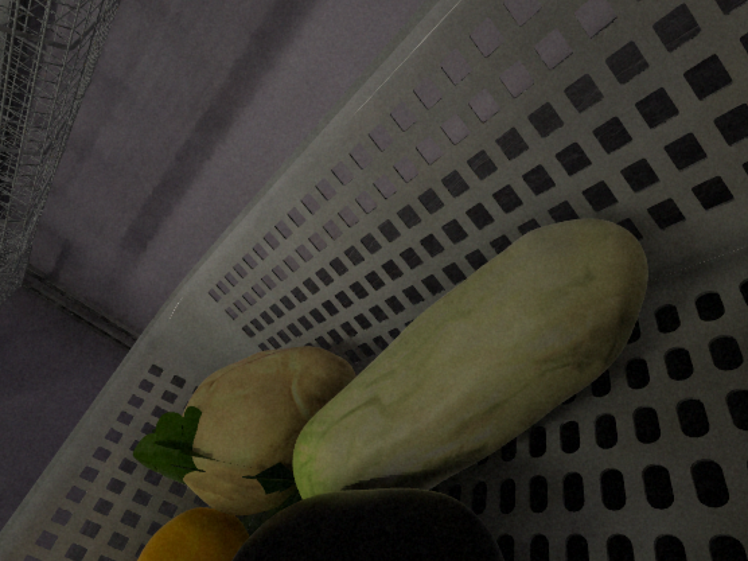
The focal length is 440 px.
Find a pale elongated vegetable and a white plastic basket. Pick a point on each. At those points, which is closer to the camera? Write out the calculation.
Pale elongated vegetable: pixel (455, 416), depth ≈ 12.4 cm
White plastic basket: pixel (207, 330), depth ≈ 26.3 cm
Comparison: 12.4 < 26.3
Closer: pale elongated vegetable
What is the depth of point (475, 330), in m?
0.123
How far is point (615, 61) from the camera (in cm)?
24.2
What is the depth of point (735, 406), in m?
0.105
